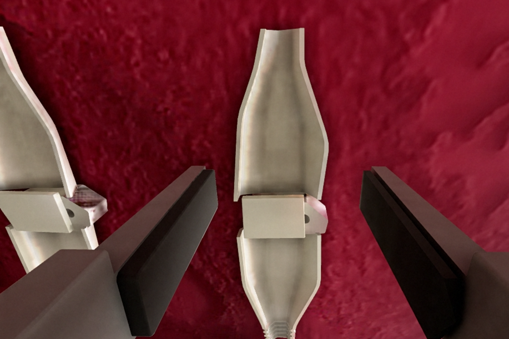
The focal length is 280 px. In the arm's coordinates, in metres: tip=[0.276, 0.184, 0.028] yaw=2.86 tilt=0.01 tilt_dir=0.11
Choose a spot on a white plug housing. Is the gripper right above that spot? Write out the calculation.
White plug housing: pixel (280, 263)
Where the gripper would land: (288, 165)
Offset right in the image ≈ -0.003 m
Offset up in the image ≈ -0.045 m
Image right, in the arm's axes = (cos(yaw), sin(yaw)) = (cos(2.86), sin(2.86)) = (-0.961, 0.278)
Image up, in the arm's axes = (-sin(yaw), cos(yaw)) = (-0.278, -0.961)
Move = offset right * image right + offset up * image up = -0.003 * (-0.961, 0.278) + (-0.045) * (-0.278, -0.961) = (0.015, 0.042) m
Target = tip + move = (0.276, 0.184) + (0.015, 0.042) = (0.291, 0.226) m
Distance to move = sqrt(0.015^2 + 0.042^2) = 0.045 m
Lined up (within 0.02 m)? 0.045 >= 0.02, so no
